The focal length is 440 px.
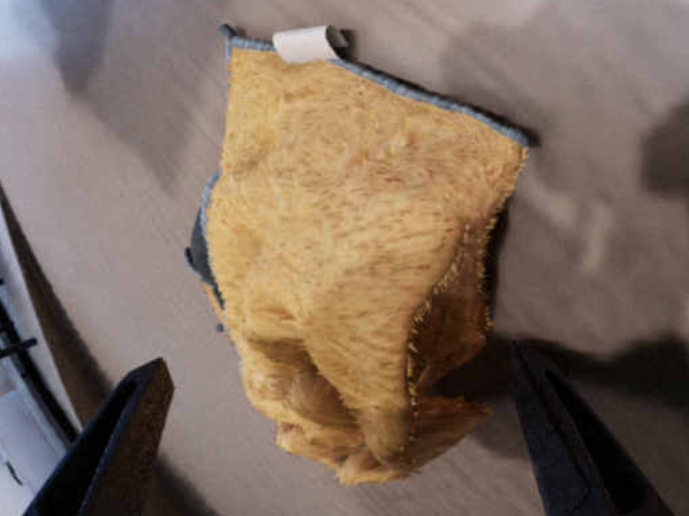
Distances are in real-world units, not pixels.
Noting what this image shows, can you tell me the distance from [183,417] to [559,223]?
356mm

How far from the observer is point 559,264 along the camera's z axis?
0.335 ft

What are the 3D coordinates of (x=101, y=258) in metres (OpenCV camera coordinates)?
(-0.196, 0.001, 0.316)

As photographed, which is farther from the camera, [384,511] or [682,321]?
[384,511]

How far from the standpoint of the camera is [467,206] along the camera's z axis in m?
0.083

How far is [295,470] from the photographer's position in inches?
10.03

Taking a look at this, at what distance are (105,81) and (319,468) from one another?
0.817ft

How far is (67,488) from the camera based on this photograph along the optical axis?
0.226ft

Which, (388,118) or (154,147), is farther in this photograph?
(154,147)

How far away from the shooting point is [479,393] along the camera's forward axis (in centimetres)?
13.6

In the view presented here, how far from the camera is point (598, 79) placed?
0.078 metres

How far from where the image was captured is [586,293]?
0.329 ft

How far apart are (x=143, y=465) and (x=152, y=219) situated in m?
0.168

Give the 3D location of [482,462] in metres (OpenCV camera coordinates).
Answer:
(0.053, 0.078, 0.149)

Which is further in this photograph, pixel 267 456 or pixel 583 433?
pixel 267 456

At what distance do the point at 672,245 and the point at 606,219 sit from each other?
0.018 metres

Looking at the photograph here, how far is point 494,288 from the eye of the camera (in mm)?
117

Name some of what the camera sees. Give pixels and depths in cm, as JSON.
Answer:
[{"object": "orange cloth", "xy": [306, 183], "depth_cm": 9.8}]
